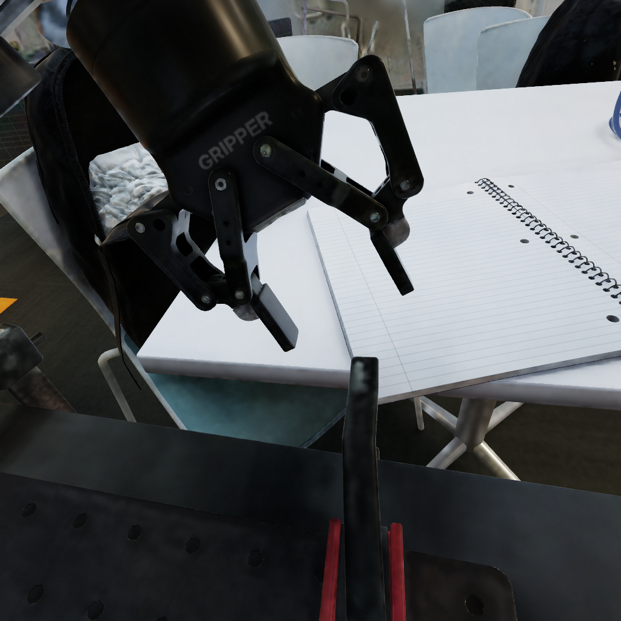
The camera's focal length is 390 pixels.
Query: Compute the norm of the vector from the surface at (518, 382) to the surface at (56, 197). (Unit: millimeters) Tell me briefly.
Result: roughly 619mm
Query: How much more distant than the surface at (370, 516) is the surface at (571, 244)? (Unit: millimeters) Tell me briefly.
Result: Looks like 216mm.
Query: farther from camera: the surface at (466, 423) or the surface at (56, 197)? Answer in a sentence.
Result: The surface at (466, 423) is the farther one.
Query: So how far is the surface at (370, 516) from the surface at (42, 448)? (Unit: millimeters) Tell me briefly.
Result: Around 176mm, point to point.
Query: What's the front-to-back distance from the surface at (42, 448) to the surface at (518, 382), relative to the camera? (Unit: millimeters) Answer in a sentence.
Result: The gap is 43mm.
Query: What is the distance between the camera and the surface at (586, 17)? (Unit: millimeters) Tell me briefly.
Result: Roughly 879mm.
